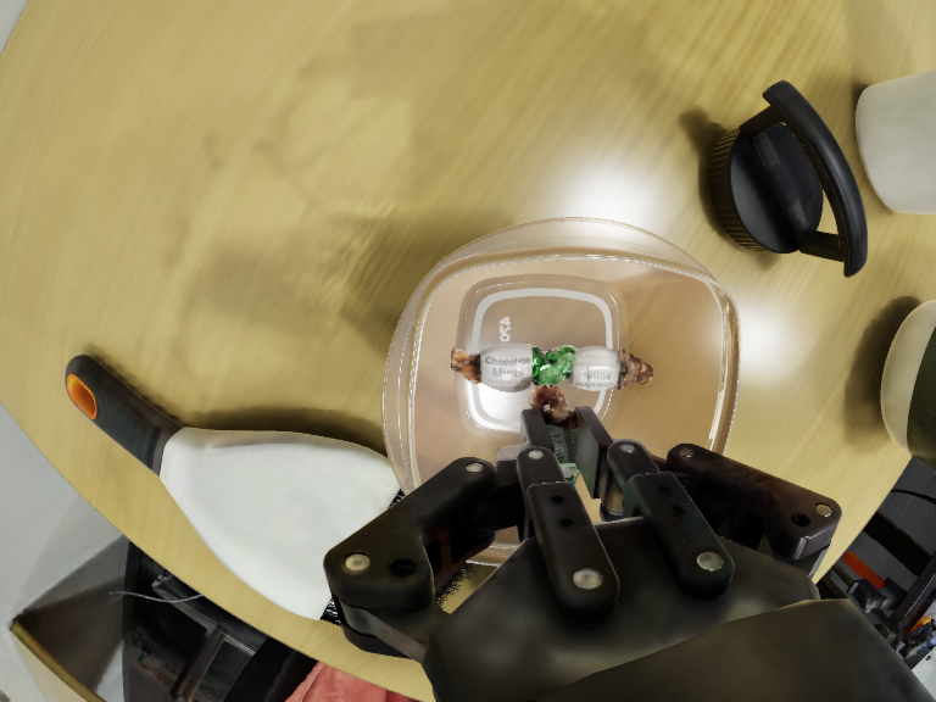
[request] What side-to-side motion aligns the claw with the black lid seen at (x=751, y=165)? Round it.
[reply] That's 10 cm to the right.
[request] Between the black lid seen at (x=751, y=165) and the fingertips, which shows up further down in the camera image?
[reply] In the camera image, the fingertips appear further down.
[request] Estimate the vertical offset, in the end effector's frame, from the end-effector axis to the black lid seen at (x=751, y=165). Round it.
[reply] Move 12 cm up.
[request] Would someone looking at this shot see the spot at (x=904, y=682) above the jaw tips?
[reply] No.
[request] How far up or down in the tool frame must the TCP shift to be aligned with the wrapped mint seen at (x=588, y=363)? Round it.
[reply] Move 2 cm up.
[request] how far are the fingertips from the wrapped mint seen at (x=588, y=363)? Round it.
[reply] 3 cm in a straight line.
